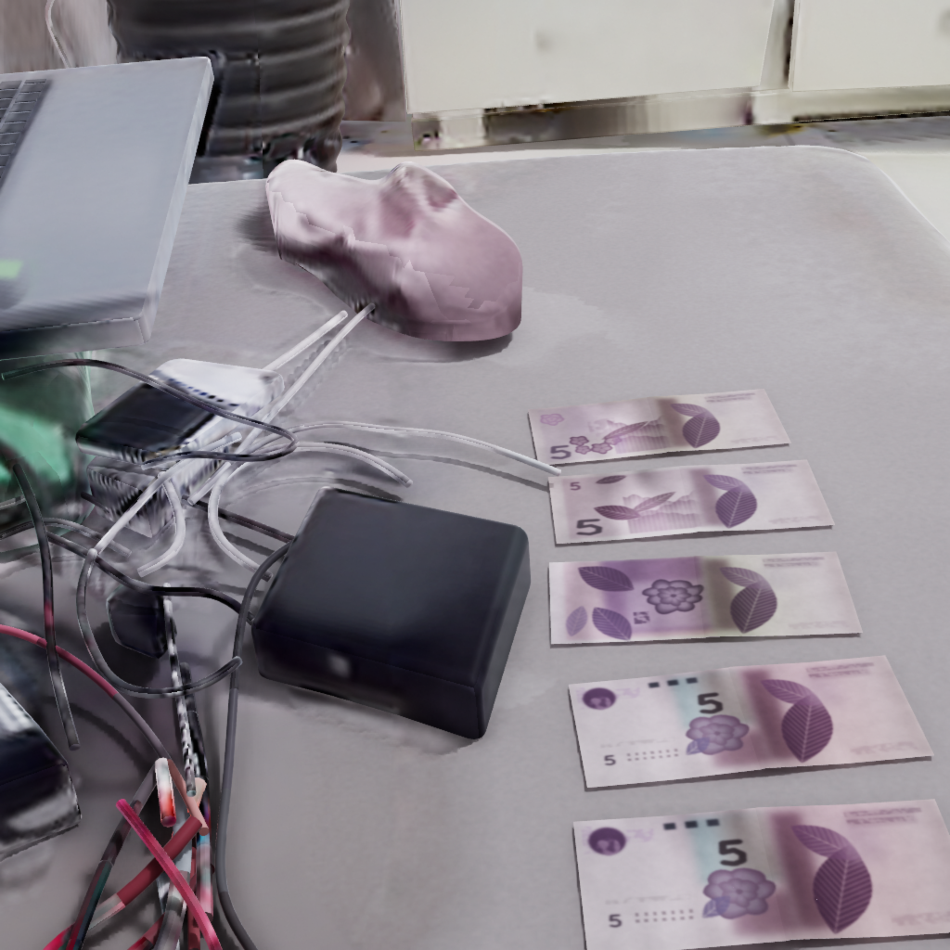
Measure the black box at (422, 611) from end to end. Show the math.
Actual size ≈ 11.1 cm
Edge pixels: (278, 568), (513, 638)
Size in pixels = √((513 - 278)² + (638 - 568)²) = 245 px
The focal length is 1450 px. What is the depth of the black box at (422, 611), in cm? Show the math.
Distance from the camera = focal length × actual size / size in pixels = 1450 × 11.1 / 245 = 65.7 cm
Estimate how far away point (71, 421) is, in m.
0.75
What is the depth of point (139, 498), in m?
0.71
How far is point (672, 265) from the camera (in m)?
0.99
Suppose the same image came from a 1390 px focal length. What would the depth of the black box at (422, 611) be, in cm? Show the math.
Distance from the camera = focal length × actual size / size in pixels = 1390 × 11.1 / 245 = 63.0 cm
